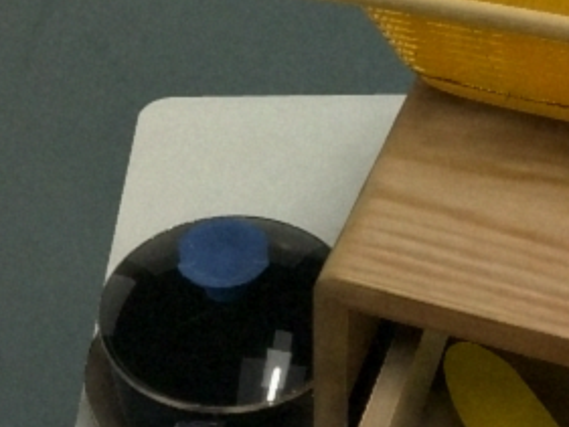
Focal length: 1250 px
Query: Estimate the true distance between the glass lid seen at x=225, y=308 and the spot at pixel x=138, y=195.
Result: Approximately 27.8 cm.
Query: Estimate the true distance between the yellow banana seen at x=507, y=421 and the spot at pixel x=397, y=353.
Result: Approximately 5.8 cm.
Query: Estimate the true distance between the spot at pixel x=29, y=377 and the spot at pixel x=248, y=164.
Result: Approximately 93.5 cm.
Query: Estimate the true distance between the spot at pixel x=92, y=284 and the spot at pixel x=65, y=322.
Result: Approximately 9.0 cm.
Query: Which one is farther, camera-wise: the glass lid seen at x=225, y=308 or the spot at pixel x=535, y=47?
Result: It's the glass lid seen at x=225, y=308.
Query: farther from camera: the spot at pixel x=248, y=164 than the yellow banana seen at x=507, y=421? Return a boolean.
Result: true
